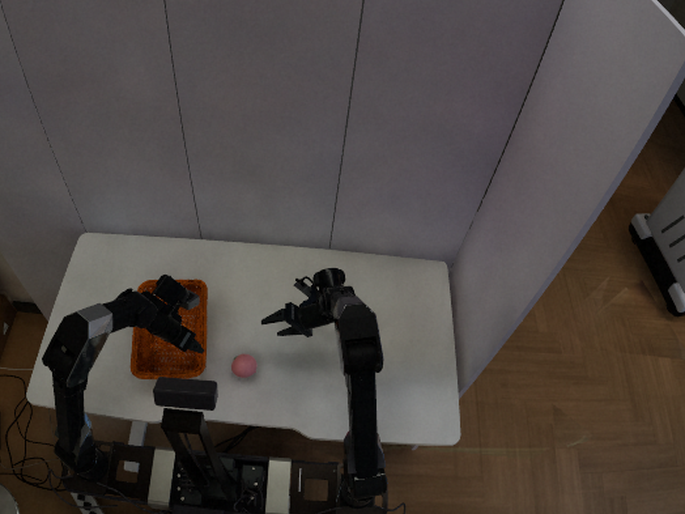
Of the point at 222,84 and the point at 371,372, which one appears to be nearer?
the point at 371,372

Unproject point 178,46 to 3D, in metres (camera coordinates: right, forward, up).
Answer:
(-0.351, 1.035, 0.463)

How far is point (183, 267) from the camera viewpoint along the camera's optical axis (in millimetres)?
1511

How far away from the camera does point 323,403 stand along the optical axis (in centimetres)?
130.4

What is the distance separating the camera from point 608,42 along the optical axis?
0.758 metres

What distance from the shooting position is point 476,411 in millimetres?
2122

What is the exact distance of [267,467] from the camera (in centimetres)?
121.9

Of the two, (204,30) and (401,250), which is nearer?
(204,30)

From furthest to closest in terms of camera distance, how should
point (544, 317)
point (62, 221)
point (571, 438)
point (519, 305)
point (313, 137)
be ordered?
1. point (544, 317)
2. point (571, 438)
3. point (62, 221)
4. point (313, 137)
5. point (519, 305)

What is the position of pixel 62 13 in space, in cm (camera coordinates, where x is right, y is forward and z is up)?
(-60.6, 94.8, 54.8)

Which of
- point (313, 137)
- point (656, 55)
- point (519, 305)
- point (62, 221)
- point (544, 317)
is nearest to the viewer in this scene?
point (656, 55)

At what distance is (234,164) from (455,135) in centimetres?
56.4

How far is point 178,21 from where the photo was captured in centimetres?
98.4

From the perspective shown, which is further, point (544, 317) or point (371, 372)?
point (544, 317)

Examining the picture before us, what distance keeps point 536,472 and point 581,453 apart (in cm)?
25.2

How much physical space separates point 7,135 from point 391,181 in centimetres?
107.7

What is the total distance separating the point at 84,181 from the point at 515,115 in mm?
1182

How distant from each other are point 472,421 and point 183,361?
1.318 metres

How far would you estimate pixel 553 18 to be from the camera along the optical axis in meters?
0.941

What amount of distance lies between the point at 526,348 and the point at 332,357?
1.315 meters

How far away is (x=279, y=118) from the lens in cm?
120.1

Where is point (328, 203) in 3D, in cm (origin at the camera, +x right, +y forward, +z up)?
(-3.8, 143.6, 14.8)

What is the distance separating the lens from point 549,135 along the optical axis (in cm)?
99.5
